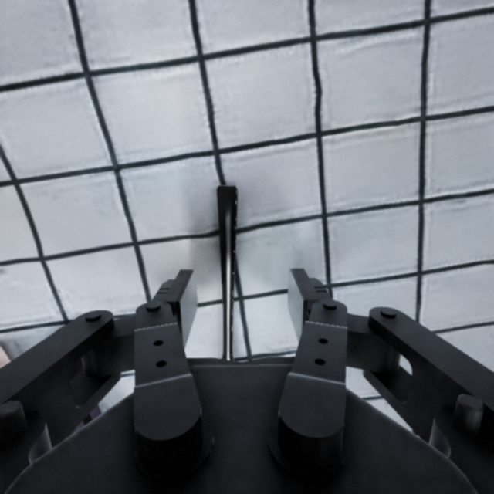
Is it an upward or downward move in the gripper's image to point at the black spoon located at (227, 253)?
Answer:
Up.
Would you say the spot at (225, 292) is less than 0.04 metres from the gripper's fingertips?
Answer:
Yes.
Lining up with the spot at (231, 350) — what's the left/right and up/down move for the gripper?
Answer:
Left 0.01 metres, down 0.04 metres.
Determine the left-right offset of the spot at (223, 304) from the fingertips.
Answer:
Left 0.01 metres.
Looking at this wrist-camera photo, should the end effector go up or down to be pointed right at the spot at (223, 304)?
Answer:
Down.
How far does the arm still need to advance before the fingertips are even with the black spoon located at (227, 253)?
Answer:
0.01 metres.
